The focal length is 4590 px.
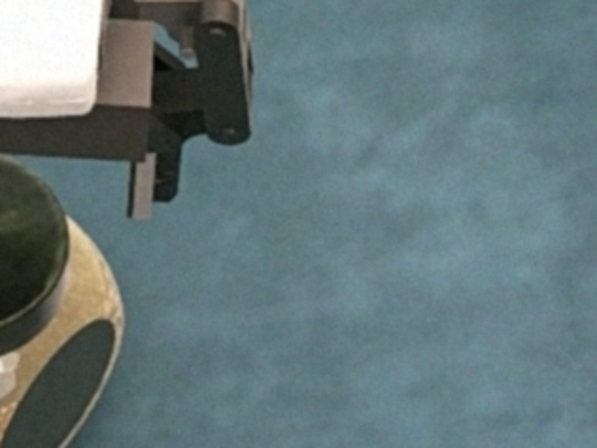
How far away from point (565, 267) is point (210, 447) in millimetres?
130

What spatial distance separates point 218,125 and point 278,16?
0.270 metres

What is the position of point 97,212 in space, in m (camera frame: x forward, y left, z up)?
(1.454, 0.064, 0.004)

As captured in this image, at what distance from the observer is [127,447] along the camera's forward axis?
1.410 meters

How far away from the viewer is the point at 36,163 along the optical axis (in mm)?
1463

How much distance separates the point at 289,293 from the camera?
4.728ft

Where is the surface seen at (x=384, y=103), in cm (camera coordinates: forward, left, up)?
(148.0, -2.8, 3.9)

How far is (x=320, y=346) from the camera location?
1431mm

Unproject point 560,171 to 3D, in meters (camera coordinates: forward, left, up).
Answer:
(1.469, -0.084, 0.017)

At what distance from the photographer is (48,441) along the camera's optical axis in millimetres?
1380

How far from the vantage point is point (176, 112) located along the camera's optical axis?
1.235m

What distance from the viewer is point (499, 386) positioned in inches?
56.15

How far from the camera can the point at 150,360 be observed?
56.16 inches

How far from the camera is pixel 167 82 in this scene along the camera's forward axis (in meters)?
1.241
